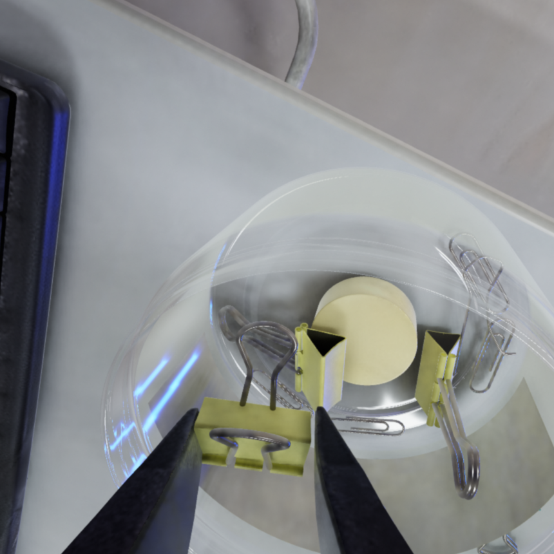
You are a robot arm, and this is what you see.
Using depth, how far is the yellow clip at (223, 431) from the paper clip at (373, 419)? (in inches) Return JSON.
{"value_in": 3.6}

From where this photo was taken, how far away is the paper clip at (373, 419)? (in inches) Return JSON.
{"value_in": 6.0}

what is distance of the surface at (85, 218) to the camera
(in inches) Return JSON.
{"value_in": 6.1}

